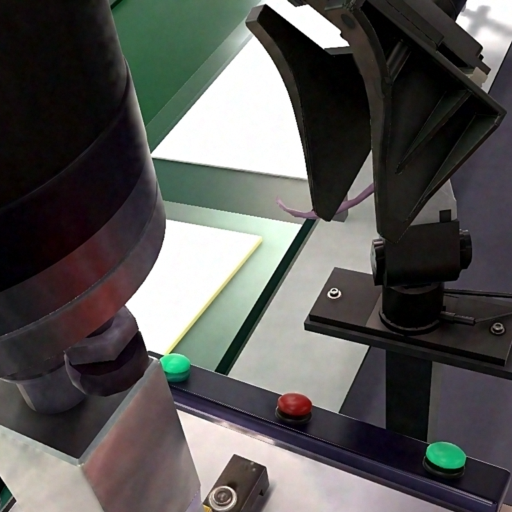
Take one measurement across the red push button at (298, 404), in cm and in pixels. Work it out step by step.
True size ≈ 2.9 cm
Edge pixels: (278, 401), (311, 407)
Apparent size = √((311 - 278)² + (407 - 401)²) = 34 px
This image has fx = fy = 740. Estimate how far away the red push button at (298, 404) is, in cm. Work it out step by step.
Distance = focal length × true size / apparent size = 740 × 2.9 / 34 = 63.1 cm
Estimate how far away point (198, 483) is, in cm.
41.9
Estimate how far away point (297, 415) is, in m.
0.648
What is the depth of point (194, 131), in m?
1.159
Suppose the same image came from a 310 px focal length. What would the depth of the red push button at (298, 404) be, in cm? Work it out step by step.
Distance = focal length × true size / apparent size = 310 × 2.9 / 34 = 26.4 cm
